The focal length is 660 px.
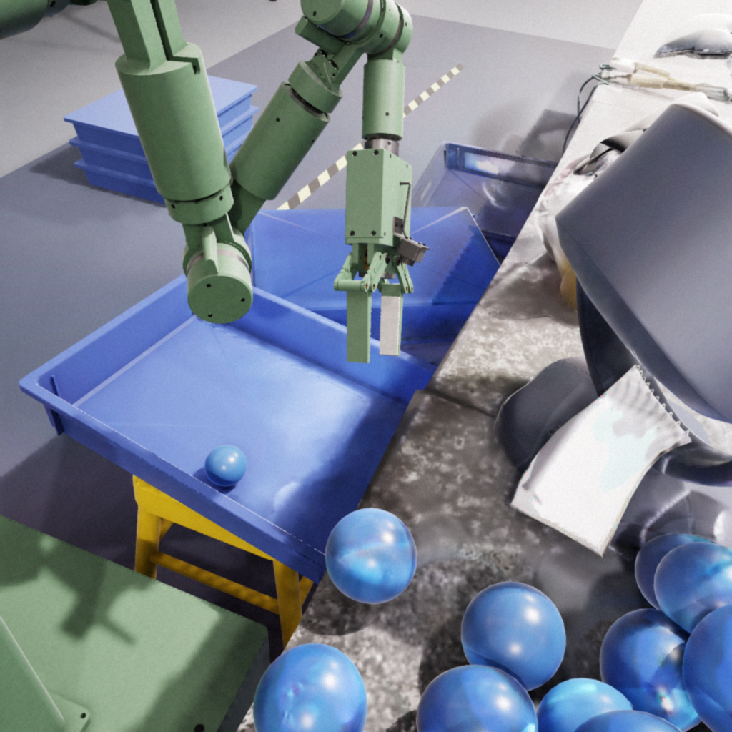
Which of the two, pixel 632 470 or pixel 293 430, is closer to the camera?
pixel 632 470

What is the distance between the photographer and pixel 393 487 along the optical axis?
1.782 feet

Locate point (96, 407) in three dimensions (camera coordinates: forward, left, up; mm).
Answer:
(1118, 458, -70)

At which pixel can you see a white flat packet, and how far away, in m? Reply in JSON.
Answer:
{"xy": [609, 460], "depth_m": 0.507}

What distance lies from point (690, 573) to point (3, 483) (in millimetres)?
1409

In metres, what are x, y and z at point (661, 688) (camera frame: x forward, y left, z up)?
(0.375, -0.169, -0.184)

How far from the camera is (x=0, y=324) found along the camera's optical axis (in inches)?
70.65

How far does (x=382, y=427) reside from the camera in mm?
1128

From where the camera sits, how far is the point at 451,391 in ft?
2.082

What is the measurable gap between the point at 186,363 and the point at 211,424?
6.52 inches

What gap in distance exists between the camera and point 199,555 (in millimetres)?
1310

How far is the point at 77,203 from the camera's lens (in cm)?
230.8

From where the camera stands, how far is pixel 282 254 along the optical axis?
1529 mm

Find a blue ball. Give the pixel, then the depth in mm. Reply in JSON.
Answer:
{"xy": [528, 654], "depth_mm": 390}

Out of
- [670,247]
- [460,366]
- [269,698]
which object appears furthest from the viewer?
[460,366]

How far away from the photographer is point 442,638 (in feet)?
1.475

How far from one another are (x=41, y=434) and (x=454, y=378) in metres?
1.214

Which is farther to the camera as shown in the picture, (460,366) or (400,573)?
(460,366)

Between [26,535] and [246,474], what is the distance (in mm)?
330
